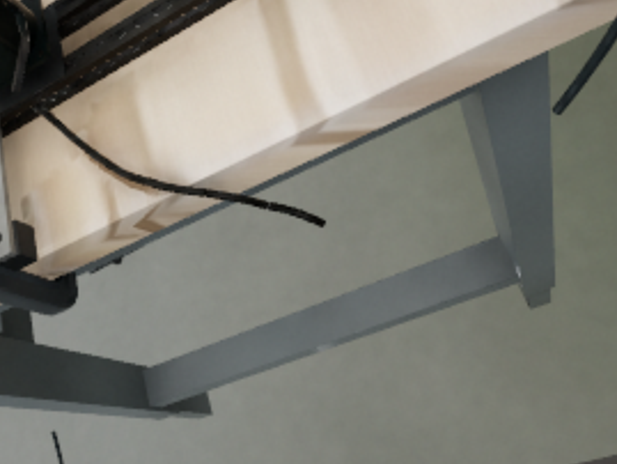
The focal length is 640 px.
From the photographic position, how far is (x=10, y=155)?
45.5cm

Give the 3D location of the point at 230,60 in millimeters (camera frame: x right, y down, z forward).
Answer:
(-50, -110, 410)

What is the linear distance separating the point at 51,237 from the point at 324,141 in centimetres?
19.5

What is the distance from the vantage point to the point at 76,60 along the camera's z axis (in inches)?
17.13

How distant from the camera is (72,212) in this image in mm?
418

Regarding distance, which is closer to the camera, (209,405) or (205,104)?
(205,104)

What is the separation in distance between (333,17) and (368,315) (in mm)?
616

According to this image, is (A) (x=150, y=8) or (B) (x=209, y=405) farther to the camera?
(B) (x=209, y=405)

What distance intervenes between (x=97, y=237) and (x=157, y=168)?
65mm

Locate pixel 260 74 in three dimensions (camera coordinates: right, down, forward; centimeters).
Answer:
(-3.0, -9.8, 39.9)

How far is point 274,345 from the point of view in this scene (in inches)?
38.72

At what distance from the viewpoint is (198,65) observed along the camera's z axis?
1.371ft

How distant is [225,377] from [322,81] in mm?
698

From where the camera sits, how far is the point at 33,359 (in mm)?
785

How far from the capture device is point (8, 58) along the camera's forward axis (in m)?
0.402

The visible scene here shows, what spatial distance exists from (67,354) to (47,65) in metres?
0.539

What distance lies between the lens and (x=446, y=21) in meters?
0.369

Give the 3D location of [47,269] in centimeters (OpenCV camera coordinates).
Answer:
(-18.7, 2.8, 43.6)

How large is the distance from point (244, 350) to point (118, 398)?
8.16 inches

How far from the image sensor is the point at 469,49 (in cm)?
36.1

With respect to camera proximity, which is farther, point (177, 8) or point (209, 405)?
point (209, 405)
